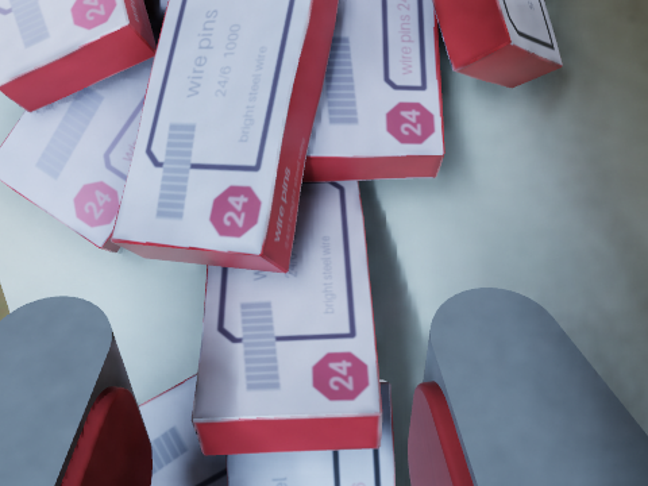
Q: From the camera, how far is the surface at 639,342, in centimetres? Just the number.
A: 19.2
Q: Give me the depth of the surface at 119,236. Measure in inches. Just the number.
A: 6.2
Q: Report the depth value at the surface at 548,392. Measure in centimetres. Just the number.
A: 10.4
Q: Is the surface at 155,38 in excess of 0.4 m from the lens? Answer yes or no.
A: No.
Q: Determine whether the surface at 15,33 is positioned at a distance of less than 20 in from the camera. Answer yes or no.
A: Yes.
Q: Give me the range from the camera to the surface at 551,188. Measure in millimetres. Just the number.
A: 196
